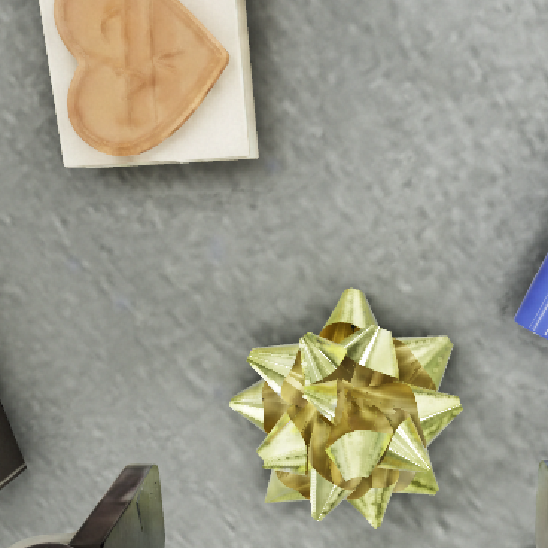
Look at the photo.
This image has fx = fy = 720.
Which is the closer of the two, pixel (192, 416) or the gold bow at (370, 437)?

The gold bow at (370, 437)

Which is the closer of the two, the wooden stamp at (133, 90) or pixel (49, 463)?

The wooden stamp at (133, 90)

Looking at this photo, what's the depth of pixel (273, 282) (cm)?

Approx. 22.4 cm

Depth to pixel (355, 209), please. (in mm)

Approx. 218 mm

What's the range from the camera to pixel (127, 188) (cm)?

Approx. 22.5 cm

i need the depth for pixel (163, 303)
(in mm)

Approx. 229 mm

